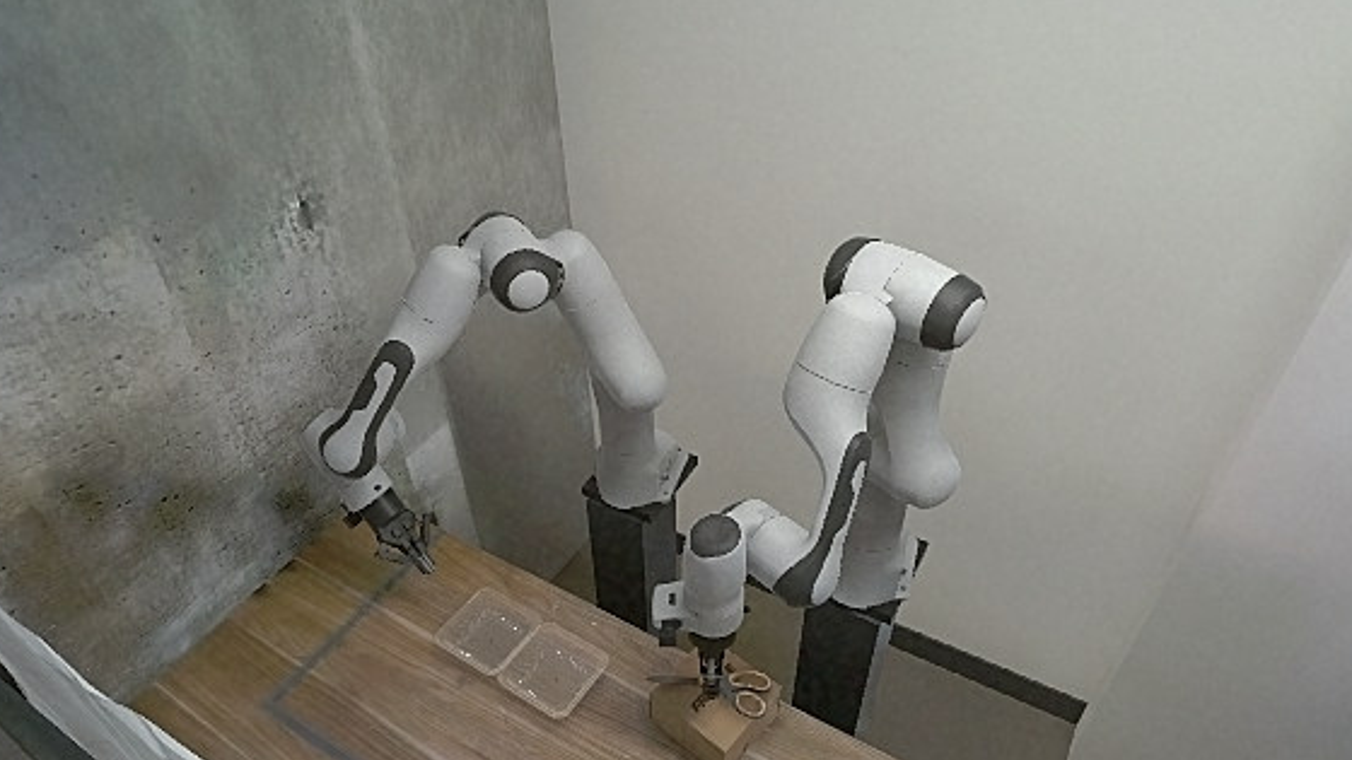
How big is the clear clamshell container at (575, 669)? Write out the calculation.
Real size ~ 28.6 cm
Edges: (459, 609), (586, 690)
Apparent size = sqrt((586 - 459)**2 + (690 - 609)**2) = 151 px
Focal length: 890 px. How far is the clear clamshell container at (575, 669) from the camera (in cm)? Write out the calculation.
Distance from the camera = focal length * real size / apparent size = 890 * 28.6 / 151 = 168.6 cm
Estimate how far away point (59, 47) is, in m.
1.168
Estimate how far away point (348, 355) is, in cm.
178.6
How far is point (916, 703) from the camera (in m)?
2.423
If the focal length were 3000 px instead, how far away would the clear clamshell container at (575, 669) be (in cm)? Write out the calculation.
Distance from the camera = focal length * real size / apparent size = 3000 * 28.6 / 151 = 568.2 cm
